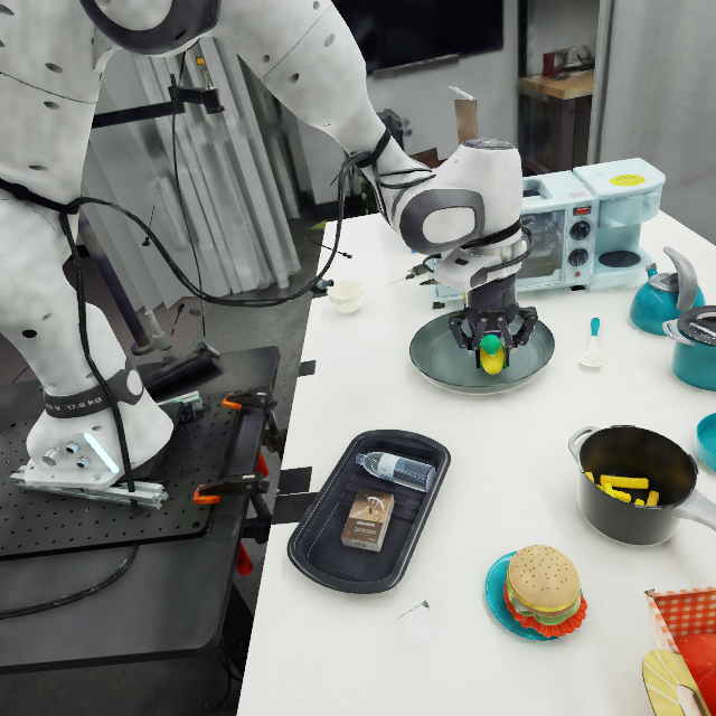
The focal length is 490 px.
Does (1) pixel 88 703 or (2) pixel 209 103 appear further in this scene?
(1) pixel 88 703

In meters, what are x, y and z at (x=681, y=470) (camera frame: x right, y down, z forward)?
(0.368, 0.128, 0.558)

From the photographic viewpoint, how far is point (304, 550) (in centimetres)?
62.3

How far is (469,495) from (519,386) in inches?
9.49

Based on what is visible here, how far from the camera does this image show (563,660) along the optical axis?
0.478 metres

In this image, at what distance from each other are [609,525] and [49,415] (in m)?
0.731

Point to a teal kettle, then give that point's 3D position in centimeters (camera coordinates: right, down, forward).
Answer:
(660, 305), at (51.5, -8.8, 83.6)

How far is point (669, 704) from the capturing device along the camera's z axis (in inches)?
13.67

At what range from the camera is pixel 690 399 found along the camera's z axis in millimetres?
723

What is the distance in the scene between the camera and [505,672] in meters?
0.479

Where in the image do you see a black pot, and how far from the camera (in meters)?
[672, 463], 0.571 meters

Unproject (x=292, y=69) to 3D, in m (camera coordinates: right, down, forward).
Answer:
(-0.068, -0.300, 0.512)

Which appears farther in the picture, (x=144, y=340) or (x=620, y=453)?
(x=144, y=340)

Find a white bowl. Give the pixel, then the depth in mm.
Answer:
[347,290], 1156 mm

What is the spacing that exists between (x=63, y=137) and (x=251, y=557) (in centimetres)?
136.0

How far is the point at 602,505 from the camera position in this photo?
53.9 centimetres

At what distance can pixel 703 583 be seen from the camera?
513 millimetres

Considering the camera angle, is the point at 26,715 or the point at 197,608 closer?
the point at 197,608

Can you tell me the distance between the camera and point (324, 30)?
50.2 cm

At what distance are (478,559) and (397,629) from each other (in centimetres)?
12.3
